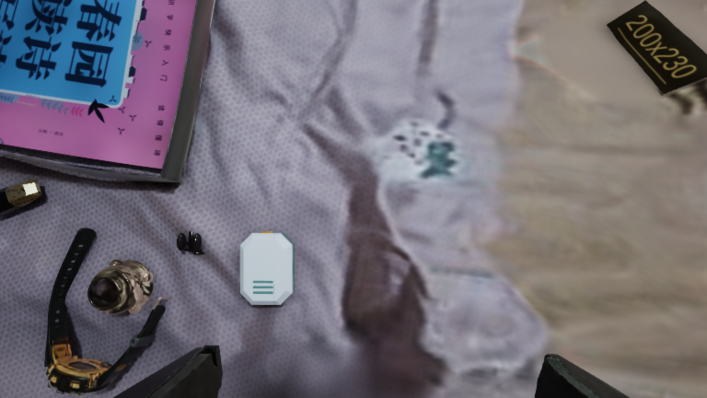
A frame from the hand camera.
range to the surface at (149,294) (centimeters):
35.6
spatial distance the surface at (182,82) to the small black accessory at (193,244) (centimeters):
13.5
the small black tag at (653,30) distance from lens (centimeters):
32.4
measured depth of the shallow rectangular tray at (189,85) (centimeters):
33.7
